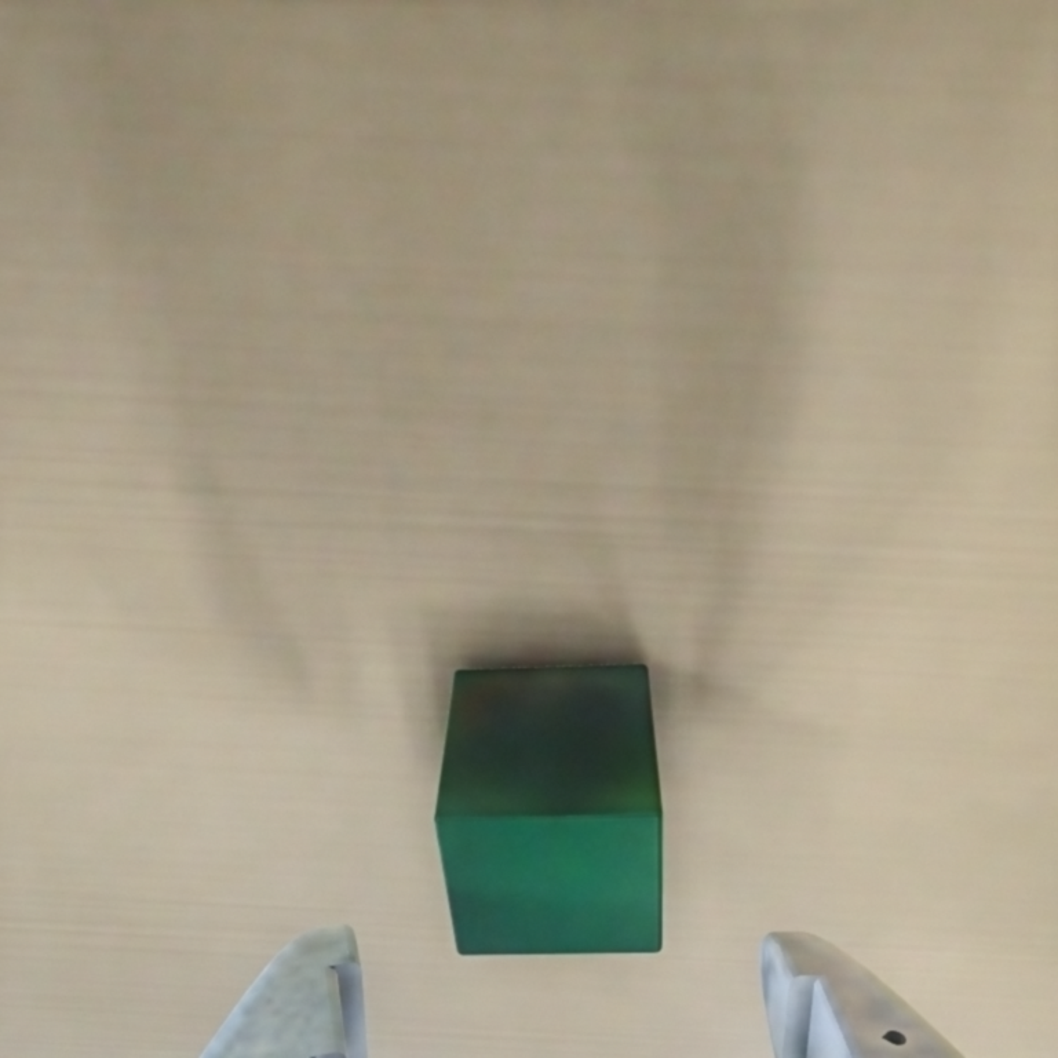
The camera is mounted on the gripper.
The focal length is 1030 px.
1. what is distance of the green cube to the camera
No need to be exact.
about 4in
